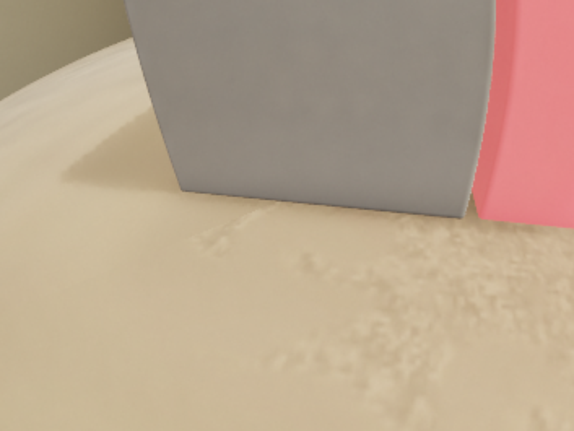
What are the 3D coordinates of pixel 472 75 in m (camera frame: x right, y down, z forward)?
(0.083, -0.061, 0.119)

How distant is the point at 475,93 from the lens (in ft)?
0.41

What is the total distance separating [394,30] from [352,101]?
4.1 centimetres

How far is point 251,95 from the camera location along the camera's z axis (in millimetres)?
160

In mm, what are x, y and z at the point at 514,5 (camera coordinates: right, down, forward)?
(102, -89, 97)

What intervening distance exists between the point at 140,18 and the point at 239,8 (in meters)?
0.06

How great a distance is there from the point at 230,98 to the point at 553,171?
184 mm

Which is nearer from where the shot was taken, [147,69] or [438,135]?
[438,135]

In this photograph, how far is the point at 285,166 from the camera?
184 millimetres

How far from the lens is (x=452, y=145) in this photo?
0.14 m

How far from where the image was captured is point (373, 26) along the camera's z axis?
120 mm

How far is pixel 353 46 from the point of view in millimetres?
129

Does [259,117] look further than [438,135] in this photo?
Yes

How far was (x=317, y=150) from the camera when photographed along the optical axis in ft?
0.56

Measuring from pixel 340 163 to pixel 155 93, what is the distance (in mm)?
118

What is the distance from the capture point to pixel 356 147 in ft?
0.53

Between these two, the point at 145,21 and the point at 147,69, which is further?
the point at 147,69

